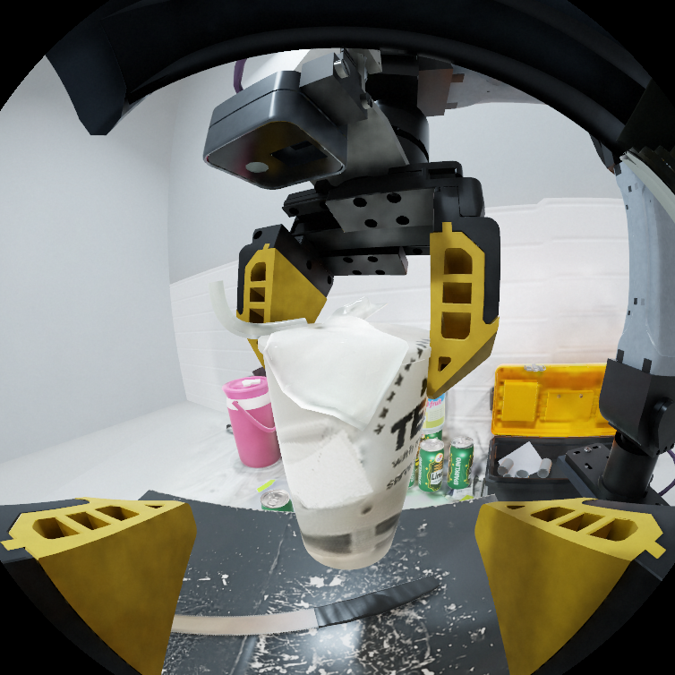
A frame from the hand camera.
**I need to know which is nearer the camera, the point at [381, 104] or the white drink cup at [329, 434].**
white drink cup at [329, 434]

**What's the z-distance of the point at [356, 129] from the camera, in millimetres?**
96

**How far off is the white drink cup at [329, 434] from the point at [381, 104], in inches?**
8.3

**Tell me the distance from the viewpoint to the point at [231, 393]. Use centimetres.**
68.1

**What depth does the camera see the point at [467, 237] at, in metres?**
0.090

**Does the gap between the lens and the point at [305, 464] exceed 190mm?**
no

